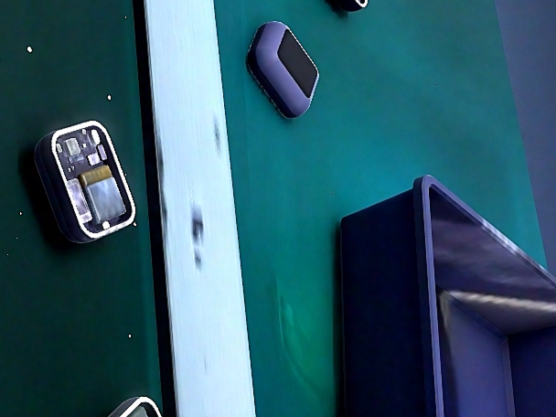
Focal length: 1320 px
The estimated width of the purple watch case seen at (284, 76) is 0.05m.
